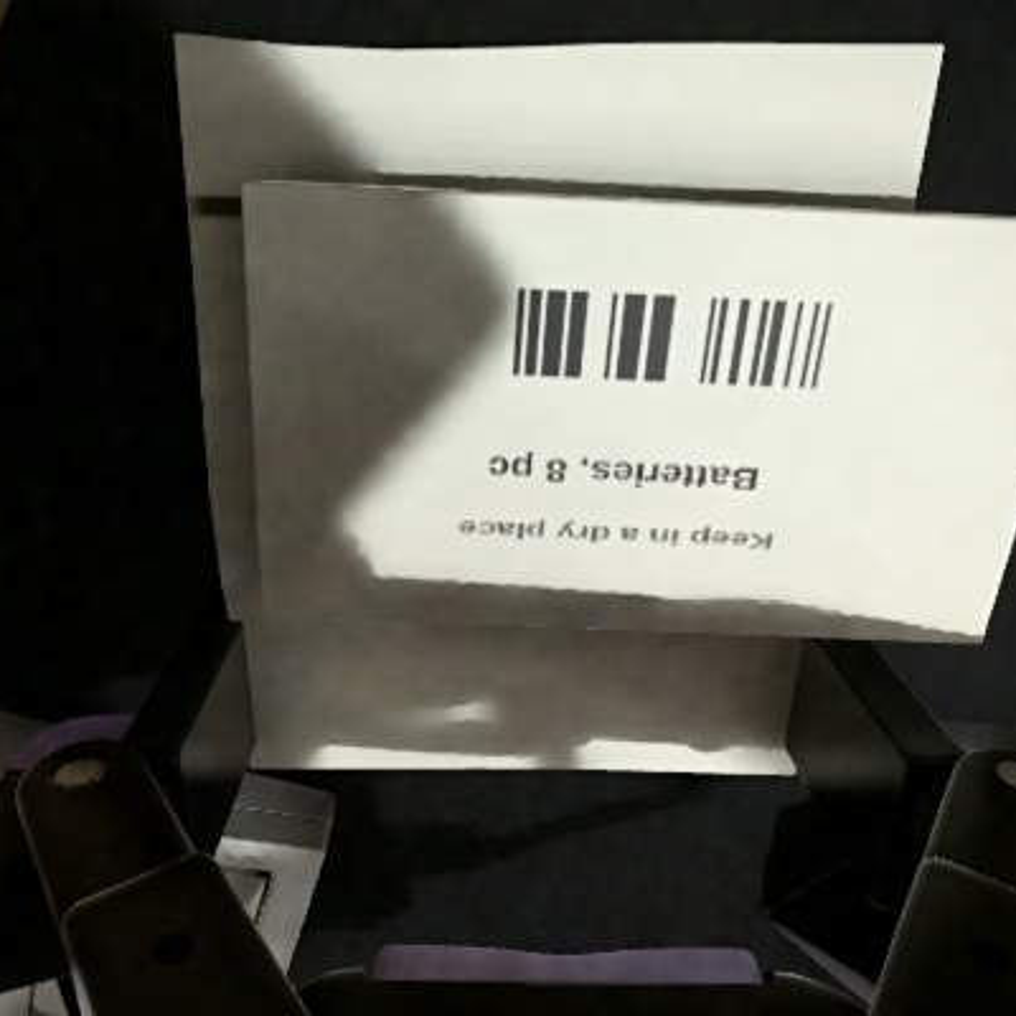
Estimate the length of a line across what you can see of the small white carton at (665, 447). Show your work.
True size ≈ 4.8 cm
Edge pixels: (658, 632), (675, 201)
Size in the image = √((675 − 658)² + (632 − 201)²) = 431 px
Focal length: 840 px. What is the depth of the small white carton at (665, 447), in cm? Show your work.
Depth = focal length × true size / size in the image = 840 × 4.8 / 431 = 9.4 cm
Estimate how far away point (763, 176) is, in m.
0.097
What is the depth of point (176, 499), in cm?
15.5
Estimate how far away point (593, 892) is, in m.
0.190
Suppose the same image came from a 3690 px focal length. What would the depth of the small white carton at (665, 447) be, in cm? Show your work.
Depth = focal length × true size / size in the image = 3690 × 4.8 / 431 = 41.1 cm
